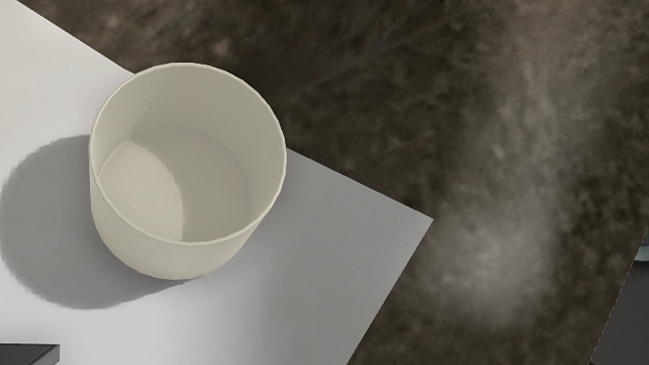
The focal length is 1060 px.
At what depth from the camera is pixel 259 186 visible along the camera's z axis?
1.032 feet

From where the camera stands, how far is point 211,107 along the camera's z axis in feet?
1.027

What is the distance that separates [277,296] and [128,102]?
73 millimetres

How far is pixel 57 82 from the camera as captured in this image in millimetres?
325

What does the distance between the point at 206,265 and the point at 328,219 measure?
0.047m

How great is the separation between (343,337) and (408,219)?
0.045 metres

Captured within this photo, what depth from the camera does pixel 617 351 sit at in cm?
117.0

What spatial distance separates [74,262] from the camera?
1.007ft

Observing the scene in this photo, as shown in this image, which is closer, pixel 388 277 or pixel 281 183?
pixel 281 183

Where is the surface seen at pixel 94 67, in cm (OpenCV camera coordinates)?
(-7.3, -3.6, 33.0)

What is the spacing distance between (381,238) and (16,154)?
0.115 metres

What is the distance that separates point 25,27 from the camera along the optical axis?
32.9cm

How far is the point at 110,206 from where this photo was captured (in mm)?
274

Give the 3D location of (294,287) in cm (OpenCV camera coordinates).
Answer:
(-0.9, 3.2, 32.0)

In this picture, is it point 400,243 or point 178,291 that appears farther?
point 400,243

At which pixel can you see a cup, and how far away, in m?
(205, 169), 0.324 m

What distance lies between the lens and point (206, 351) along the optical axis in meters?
0.307

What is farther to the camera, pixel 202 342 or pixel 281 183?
pixel 202 342
